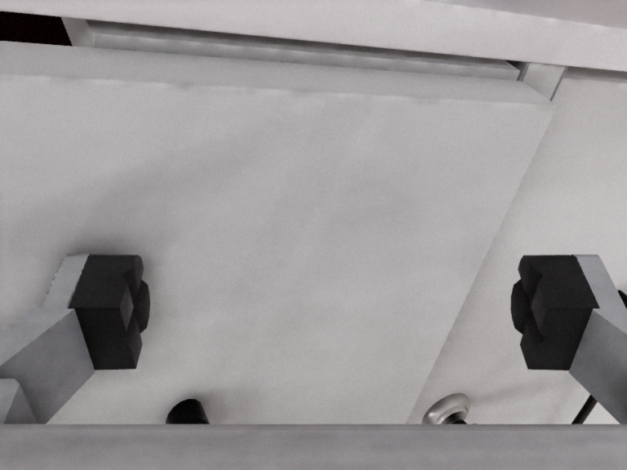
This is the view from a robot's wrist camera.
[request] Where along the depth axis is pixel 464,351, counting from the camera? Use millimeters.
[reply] 259 mm
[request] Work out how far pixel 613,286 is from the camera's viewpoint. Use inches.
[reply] 5.0 in
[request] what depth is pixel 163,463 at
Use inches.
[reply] 3.4 in
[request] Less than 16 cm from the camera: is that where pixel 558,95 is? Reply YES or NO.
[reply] NO
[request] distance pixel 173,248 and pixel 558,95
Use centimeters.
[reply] 12.1 cm
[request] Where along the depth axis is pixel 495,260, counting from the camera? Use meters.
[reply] 0.231 m
